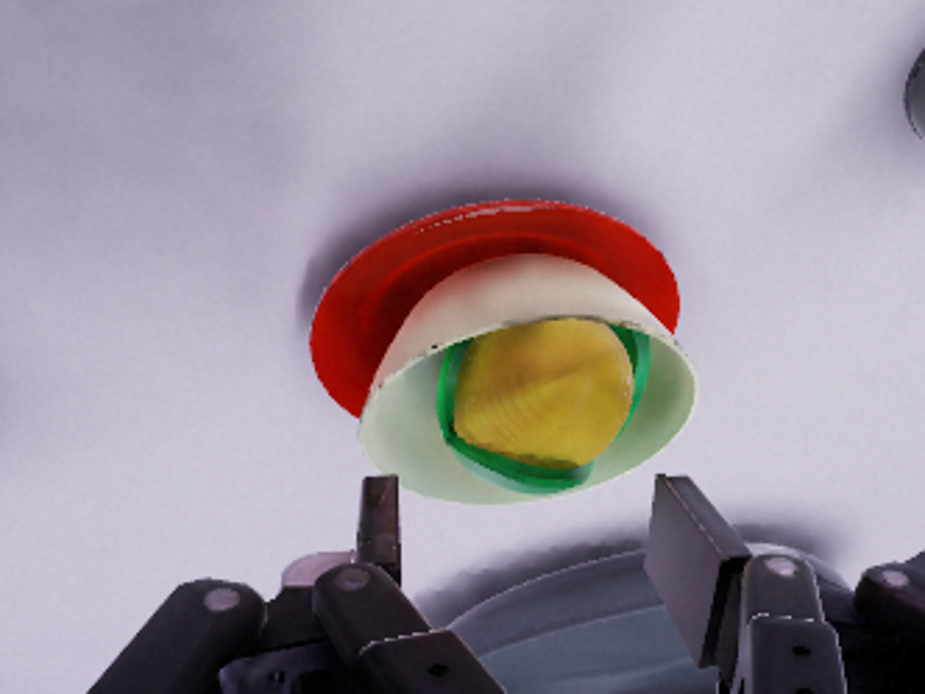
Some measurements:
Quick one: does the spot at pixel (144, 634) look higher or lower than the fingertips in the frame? Lower.
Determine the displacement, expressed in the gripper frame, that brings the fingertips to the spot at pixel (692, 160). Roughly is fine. 0.04 m right / 0.07 m up / 0.04 m forward.
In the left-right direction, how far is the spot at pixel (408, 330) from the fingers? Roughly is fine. 0.02 m left.
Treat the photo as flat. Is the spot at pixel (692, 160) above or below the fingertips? Above.
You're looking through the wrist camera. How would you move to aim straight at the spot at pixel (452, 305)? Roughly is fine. 0.01 m left / 0.04 m up.
